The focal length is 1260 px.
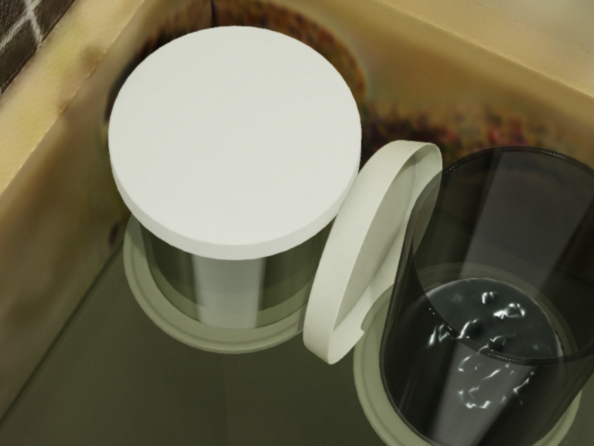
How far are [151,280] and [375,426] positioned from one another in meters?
0.100

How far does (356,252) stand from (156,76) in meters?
0.087

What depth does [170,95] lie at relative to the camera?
1.336 feet

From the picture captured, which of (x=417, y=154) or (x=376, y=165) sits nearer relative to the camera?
(x=376, y=165)

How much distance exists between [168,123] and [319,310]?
0.253 ft

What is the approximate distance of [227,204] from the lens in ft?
1.280

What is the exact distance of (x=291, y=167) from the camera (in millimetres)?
397

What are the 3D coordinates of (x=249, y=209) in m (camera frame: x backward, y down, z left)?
(-0.390, -0.004, 0.015)

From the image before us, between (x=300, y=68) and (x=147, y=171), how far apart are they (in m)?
0.062

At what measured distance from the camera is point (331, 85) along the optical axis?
410 millimetres

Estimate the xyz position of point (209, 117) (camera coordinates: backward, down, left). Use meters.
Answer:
(-0.404, -0.034, 0.028)

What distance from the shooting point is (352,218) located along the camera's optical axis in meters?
0.397

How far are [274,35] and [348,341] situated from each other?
0.115 metres

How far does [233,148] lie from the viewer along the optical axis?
1.310ft

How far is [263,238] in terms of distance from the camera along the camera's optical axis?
0.386 m

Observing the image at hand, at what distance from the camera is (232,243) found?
38.5 centimetres

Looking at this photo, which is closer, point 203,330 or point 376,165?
point 376,165

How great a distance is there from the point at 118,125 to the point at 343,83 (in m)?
0.074

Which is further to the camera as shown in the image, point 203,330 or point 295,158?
point 203,330

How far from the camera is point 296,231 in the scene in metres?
0.388

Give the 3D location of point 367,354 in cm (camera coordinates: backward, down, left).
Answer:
(-46.0, 4.8, -2.6)
